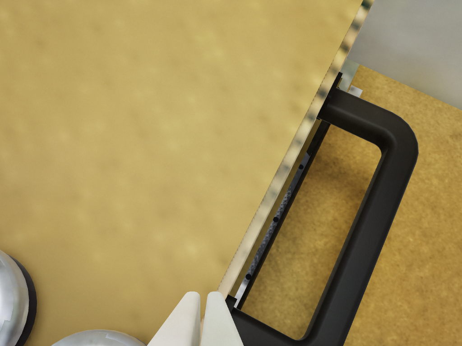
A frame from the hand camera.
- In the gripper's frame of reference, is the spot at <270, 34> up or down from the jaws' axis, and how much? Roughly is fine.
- In the gripper frame, the vertical correction needed to align with the spot at <270, 34> is 13 cm up.
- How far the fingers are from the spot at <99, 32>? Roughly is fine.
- The Euclidean distance from the gripper fingertips to the spot at <99, 32> is 23 cm.
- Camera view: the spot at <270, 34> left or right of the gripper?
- To grasp the spot at <270, 34>, the jaws have to slide right.
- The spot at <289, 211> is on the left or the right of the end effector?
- With respect to the fingers, the spot at <289, 211> is located on the right.
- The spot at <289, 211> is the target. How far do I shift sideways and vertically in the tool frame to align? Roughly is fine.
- Aligning the claw with the spot at <289, 211> in the gripper's own frame takes 7 cm right and 3 cm down.
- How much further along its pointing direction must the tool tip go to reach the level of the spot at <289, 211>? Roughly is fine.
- The forward distance from the fingertips along the approach axis to the spot at <289, 211> is 34 cm.
